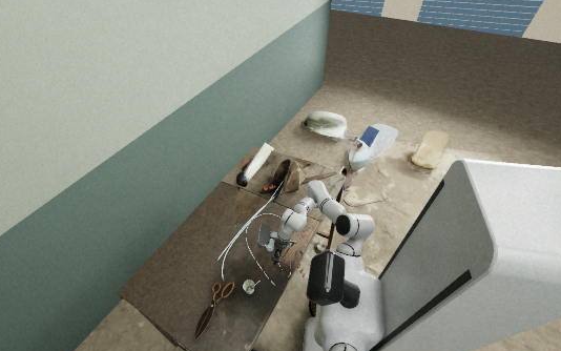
(1) Need the farther of point (334, 331) and the large scissors at pixel (203, 323) from the camera.
A: the large scissors at pixel (203, 323)
B: point (334, 331)
Solution: A
(2) Seen from the camera, which is farther off, point (193, 108) or the brown cloth at pixel (291, 184)?
A: point (193, 108)
B: the brown cloth at pixel (291, 184)
Solution: A
(3) I need to know: is point (164, 230) over 3.5 meters from the camera?
A: Yes
B: No
Solution: B
(4) i need the depth for point (126, 255)
A: 1.7 meters
B: 0.8 meters
Solution: A
